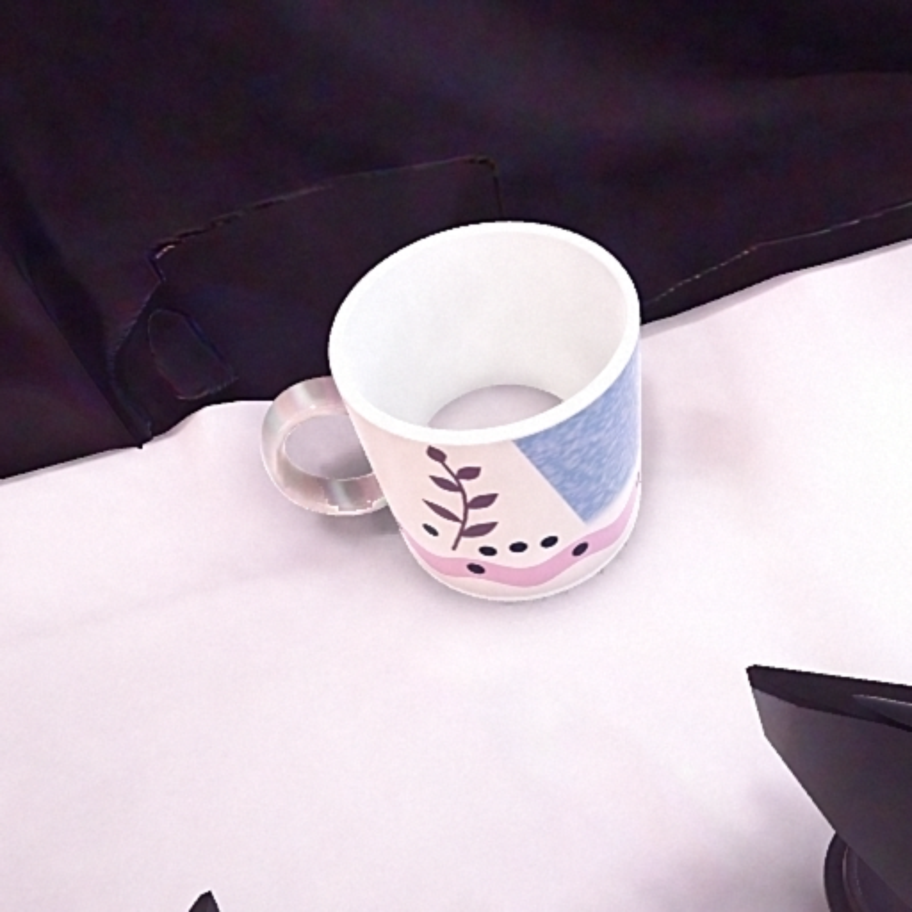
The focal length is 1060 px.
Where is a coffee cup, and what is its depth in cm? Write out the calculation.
Location: (488, 316)
Edge pixels: (408, 546), (578, 235)
Span in pixels = √((578 − 408)² + (546 − 235)²) = 354 px
Physical span ≈ 10.2 cm
Depth = focal length × physical span / span in pixels = 1060 × 10.2 / 354 = 30.5 cm
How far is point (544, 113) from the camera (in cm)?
34.1
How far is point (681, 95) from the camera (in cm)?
35.4
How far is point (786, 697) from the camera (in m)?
0.124
